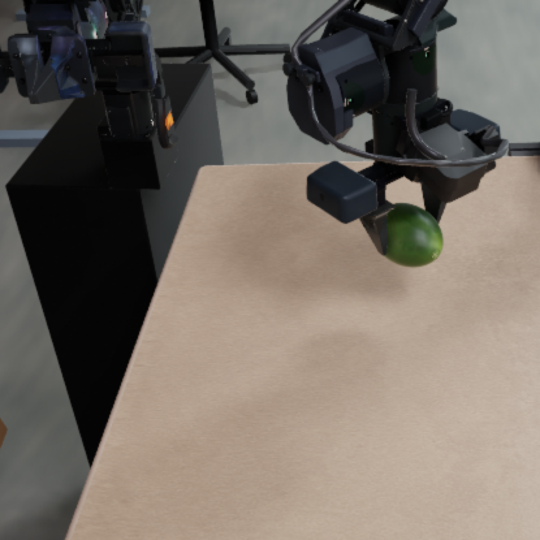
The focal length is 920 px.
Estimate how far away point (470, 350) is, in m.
0.865
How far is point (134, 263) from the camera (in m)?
1.292
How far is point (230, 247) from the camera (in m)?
1.030
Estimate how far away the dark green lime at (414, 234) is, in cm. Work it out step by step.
Actual size ≈ 5.9 cm
Opposite edges: (412, 267), (416, 205)
Size in the image = √((416 − 412)² + (267 − 205)²) = 62 px
Distance = focal length × actual size / size in the image = 920 × 5.9 / 62 = 87.5 cm
